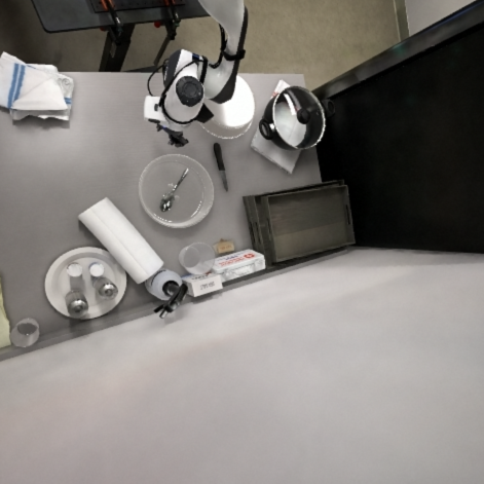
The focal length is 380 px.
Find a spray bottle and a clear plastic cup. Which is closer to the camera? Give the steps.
Spray bottle: at (151, 282), depth ≈ 121.4 cm
Clear plastic cup: at (201, 255), depth ≈ 138.9 cm
Depths: 121.4 < 138.9
Answer: spray bottle
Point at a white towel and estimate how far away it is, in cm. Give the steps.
Pixel: (16, 81)
Edge pixels: (19, 120), (35, 63)
Size in pixels = √((35 - 19)² + (120 - 63)²) = 59 px
True size ≈ 18.1 cm
Depth = focal length · true size / size in pixels = 380 · 18.1 / 59 = 116.6 cm
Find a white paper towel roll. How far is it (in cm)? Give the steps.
Pixel: (134, 250)
Edge pixels: (91, 206), (152, 274)
Size in pixels = √((152 - 91)² + (274 - 206)²) = 91 px
True size ≈ 27.5 cm
Depth = focal length · true size / size in pixels = 380 · 27.5 / 91 = 114.8 cm
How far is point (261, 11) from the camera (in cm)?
255.0
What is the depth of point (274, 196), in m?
1.482
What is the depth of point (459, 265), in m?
1.134
